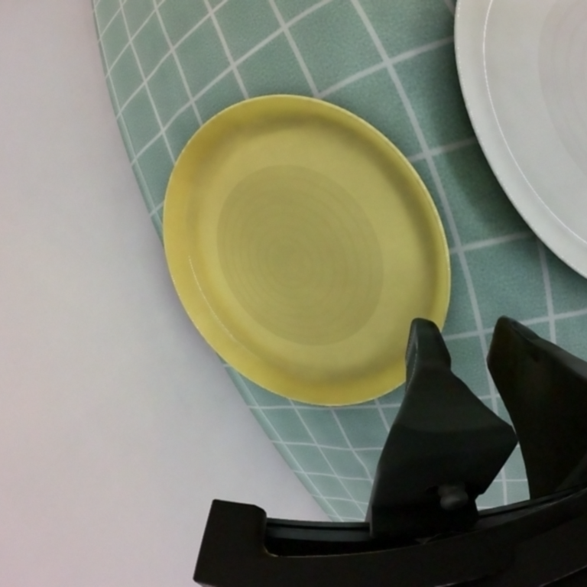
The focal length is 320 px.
[request] Which way and how far, horizontally and vertically, to line the fingers up with pixel (338, 56)?
A) right by 48 mm, down by 114 mm
B) left by 48 mm, down by 114 mm
C) left by 48 mm, up by 114 mm
D) right by 48 mm, up by 114 mm
[reply] C) left by 48 mm, up by 114 mm
[request] If the gripper moves 50 mm in the direction it points, is it still short of the yellow plate at (276, 218), or not?
A) No
B) Yes
[reply] B) Yes
[request] How far off are the gripper fingertips from pixel (405, 265)?
A) 25 mm
B) 12 mm
C) 6 mm
D) 50 mm
[reply] D) 50 mm
